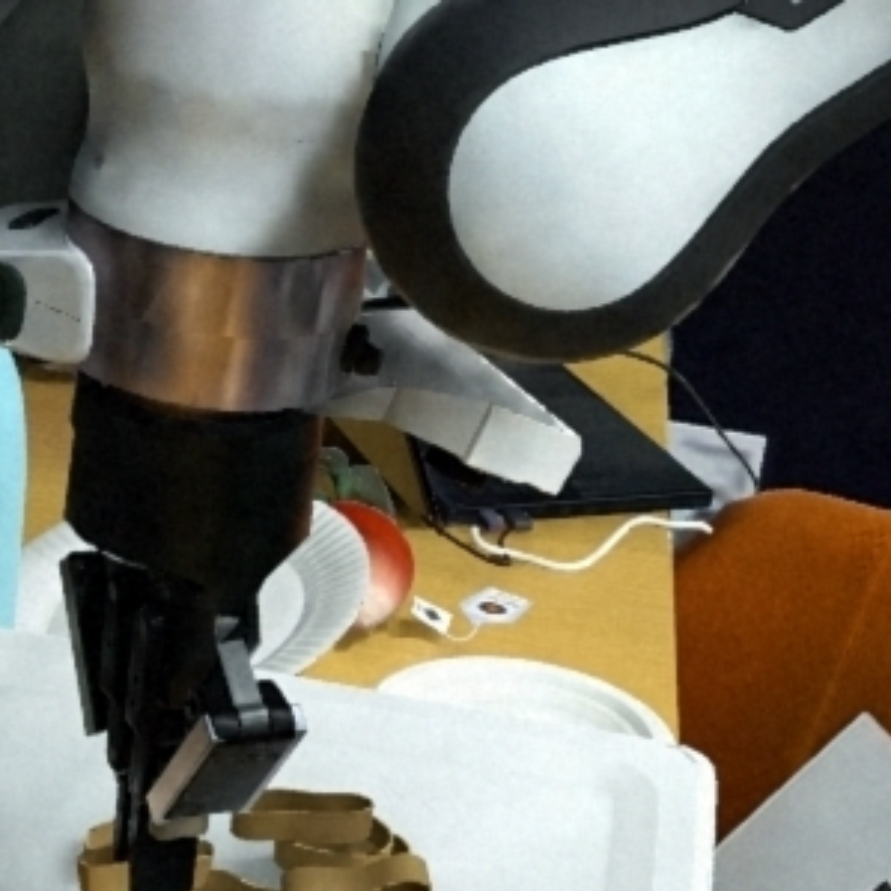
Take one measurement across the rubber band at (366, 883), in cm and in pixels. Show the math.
True size ≈ 5.3 cm
Edge pixels: (283, 890), (428, 878)
Apparent size = √((428 - 283)² + (890 - 878)²) = 145 px
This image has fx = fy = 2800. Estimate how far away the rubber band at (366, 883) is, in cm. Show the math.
Depth = focal length · true size / apparent size = 2800 · 5.3 / 145 = 102.3 cm
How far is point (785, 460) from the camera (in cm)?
282.6
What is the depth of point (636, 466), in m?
1.90
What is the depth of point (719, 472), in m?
2.83
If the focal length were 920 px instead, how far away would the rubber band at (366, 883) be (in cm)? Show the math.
Depth = focal length · true size / apparent size = 920 · 5.3 / 145 = 33.6 cm
